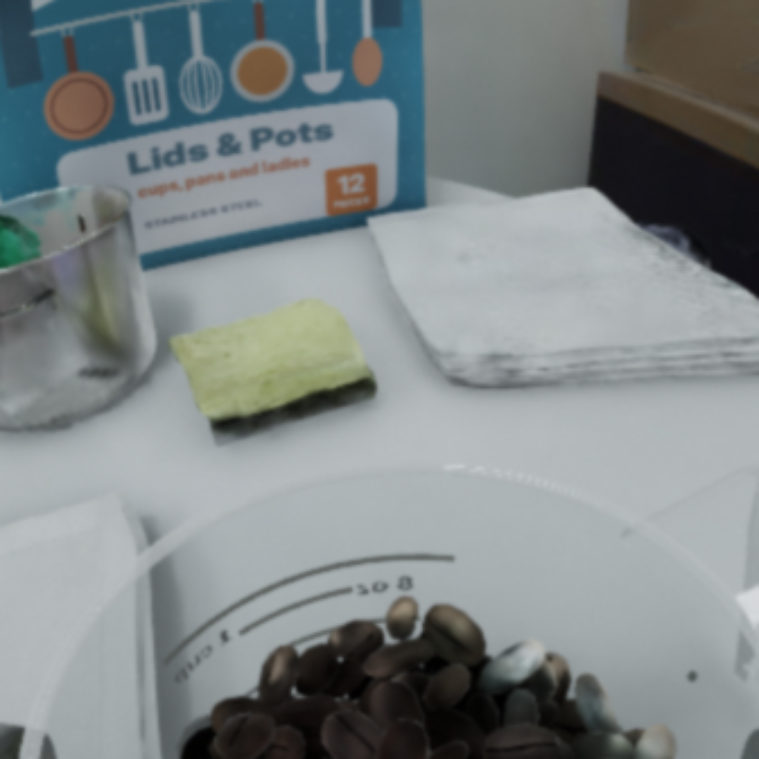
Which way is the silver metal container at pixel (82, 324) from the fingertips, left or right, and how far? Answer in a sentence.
To be in line with the silver metal container at pixel (82, 324), the fingertips should slide 11.5 cm to the left.
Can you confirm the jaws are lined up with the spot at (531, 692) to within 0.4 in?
no
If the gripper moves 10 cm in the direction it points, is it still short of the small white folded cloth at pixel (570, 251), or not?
yes
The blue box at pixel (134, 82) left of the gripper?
yes
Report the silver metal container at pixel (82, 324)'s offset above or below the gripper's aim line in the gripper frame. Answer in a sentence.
For the arm to point straight at the silver metal container at pixel (82, 324), its up/down shift in the gripper's frame is 5.7 cm up.
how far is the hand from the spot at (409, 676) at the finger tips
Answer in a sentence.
From the fingertips, the distance to the spot at (409, 676) comes to 1.0 cm.
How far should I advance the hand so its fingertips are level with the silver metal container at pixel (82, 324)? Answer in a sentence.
Measured along the approach axis, the fingertips are short of the silver metal container at pixel (82, 324) by 15.4 cm.
